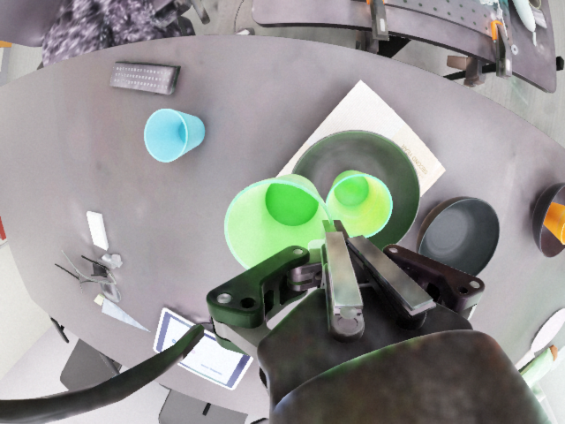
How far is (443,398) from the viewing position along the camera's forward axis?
25mm

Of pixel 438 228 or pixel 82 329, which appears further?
pixel 82 329

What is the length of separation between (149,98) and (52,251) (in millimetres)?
728

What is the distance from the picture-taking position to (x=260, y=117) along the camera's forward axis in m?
0.368

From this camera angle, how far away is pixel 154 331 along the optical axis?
625 mm

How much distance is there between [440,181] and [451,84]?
0.169 metres

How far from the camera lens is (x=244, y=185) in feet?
1.357

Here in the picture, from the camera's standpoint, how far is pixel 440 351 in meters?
0.035

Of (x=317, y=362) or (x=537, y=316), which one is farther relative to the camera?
(x=537, y=316)

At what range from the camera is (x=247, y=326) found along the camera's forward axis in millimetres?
82

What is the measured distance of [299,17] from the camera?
28.4 cm

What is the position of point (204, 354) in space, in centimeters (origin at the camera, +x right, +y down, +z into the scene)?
(-21.0, 38.4, 55.9)

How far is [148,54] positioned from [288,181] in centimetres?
42.3

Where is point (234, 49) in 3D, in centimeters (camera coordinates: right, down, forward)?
(-7.8, -26.3, 33.2)

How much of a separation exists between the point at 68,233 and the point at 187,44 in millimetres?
646

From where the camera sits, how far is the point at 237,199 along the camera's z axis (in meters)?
0.165

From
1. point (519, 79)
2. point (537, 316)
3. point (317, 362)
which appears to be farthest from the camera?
point (519, 79)
